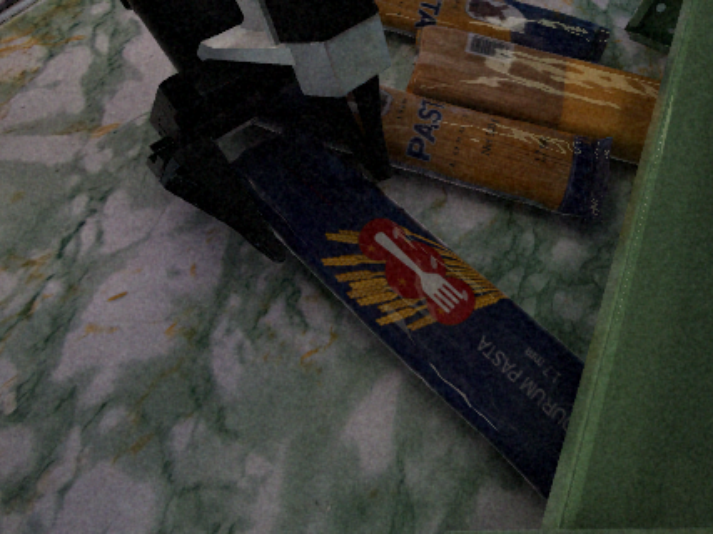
<question>Which one is less deep in the scene, pixel (645, 367) or the blue pasta bag @ (348, 251)?</question>
<answer>pixel (645, 367)</answer>
<question>depth from camera for pixel (398, 266)
In cm, please.</question>
<answer>26.2 centimeters</answer>
<question>Can you tell how far pixel (97, 486) is from the camera? In cm, please.</question>
<answer>23.5 centimeters</answer>
